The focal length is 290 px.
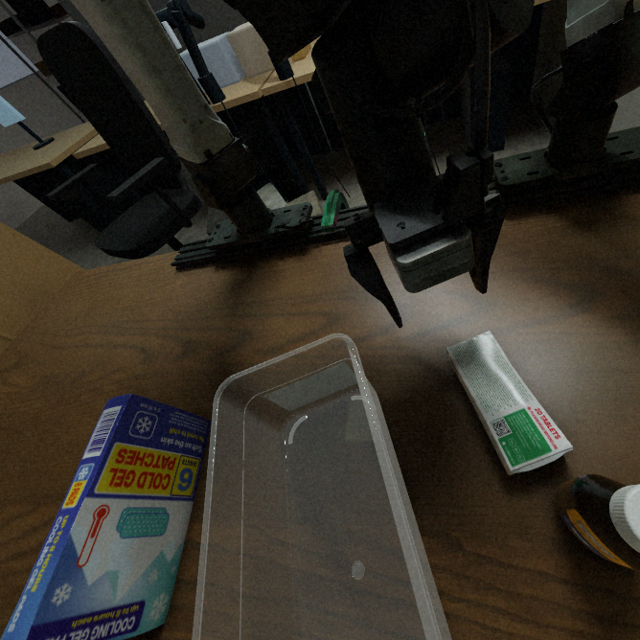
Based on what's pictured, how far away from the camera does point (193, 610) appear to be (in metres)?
0.294

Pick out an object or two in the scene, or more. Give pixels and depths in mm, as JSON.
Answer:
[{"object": "blue box", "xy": [138, 512], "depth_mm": 305}, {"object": "white box", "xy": [500, 414], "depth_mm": 218}, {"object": "dark bottle", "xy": [596, 523], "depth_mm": 134}]

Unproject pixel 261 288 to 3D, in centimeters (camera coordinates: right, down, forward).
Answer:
(-7.2, -5.8, 50.2)

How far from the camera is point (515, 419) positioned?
0.688 feet

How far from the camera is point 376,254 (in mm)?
428

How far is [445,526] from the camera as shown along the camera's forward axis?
0.739 feet

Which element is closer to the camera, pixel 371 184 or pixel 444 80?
pixel 444 80

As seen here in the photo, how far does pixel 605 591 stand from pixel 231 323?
485 millimetres

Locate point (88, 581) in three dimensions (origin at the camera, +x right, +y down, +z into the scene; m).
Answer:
(-0.153, 0.187, 0.267)

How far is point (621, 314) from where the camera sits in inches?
8.90

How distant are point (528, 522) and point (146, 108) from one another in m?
1.750

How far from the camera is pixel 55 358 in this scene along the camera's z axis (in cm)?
64.0

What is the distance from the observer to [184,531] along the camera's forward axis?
1.096 feet

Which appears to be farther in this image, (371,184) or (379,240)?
(379,240)

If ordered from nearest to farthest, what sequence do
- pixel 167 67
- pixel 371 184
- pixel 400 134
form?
pixel 400 134 < pixel 371 184 < pixel 167 67

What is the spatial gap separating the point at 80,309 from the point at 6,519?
14.92 inches

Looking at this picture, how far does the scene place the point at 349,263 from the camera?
0.726ft

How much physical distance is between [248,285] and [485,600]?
47.5 cm
